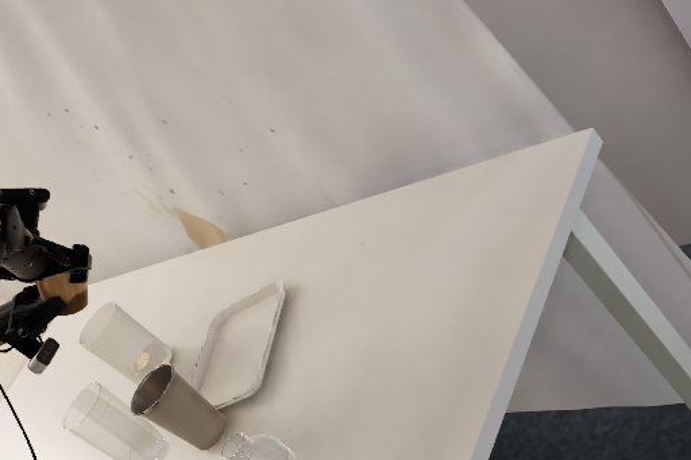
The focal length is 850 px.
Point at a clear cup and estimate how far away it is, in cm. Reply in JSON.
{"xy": [95, 409], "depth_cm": 125.9}
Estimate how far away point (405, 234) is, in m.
1.237
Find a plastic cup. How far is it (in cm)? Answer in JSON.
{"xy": [132, 354], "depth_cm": 150.4}
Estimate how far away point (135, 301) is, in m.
1.865
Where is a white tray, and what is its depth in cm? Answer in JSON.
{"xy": [230, 336], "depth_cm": 143.1}
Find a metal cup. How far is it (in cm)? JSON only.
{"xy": [174, 394], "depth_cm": 120.2}
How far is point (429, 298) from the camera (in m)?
1.099
